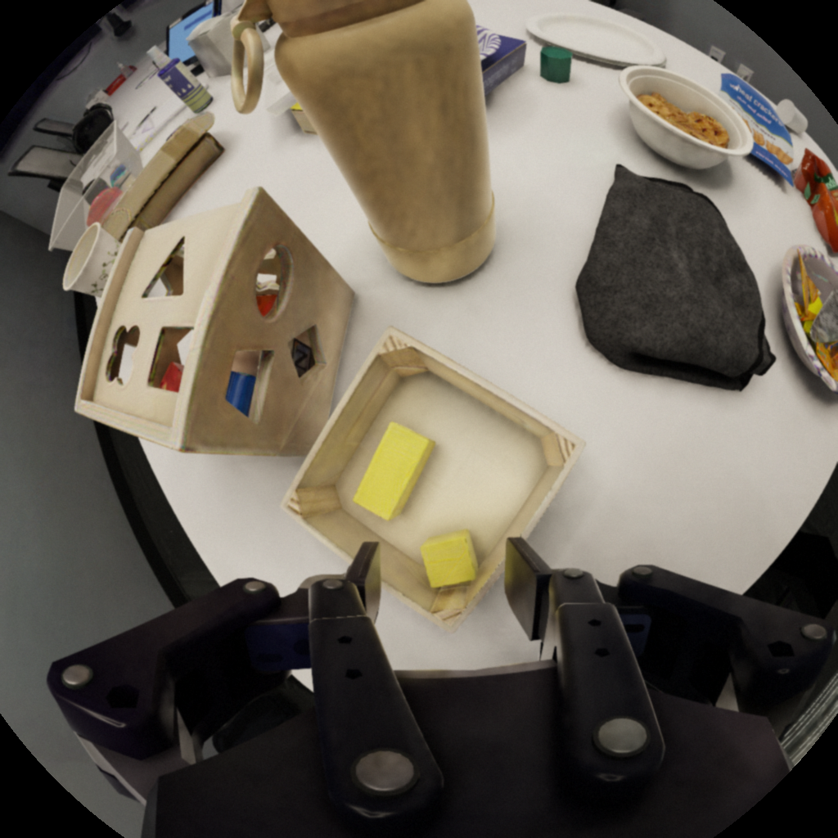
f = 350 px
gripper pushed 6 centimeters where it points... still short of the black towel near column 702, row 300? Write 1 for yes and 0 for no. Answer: 0
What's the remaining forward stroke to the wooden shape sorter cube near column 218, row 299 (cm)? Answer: 1.4 centimeters
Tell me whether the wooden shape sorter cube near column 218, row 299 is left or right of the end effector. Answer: left
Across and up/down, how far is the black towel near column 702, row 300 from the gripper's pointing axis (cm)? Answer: right 18.0 centimeters and up 13.4 centimeters
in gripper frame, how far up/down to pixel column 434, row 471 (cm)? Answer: up 1.9 centimeters
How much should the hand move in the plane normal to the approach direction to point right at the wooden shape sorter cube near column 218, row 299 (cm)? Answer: left 10.1 centimeters and up 11.0 centimeters
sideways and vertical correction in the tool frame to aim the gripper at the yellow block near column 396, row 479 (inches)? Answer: left 0.9 inches and up 0.7 inches
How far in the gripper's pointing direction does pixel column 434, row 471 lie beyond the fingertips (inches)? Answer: 4.8 inches
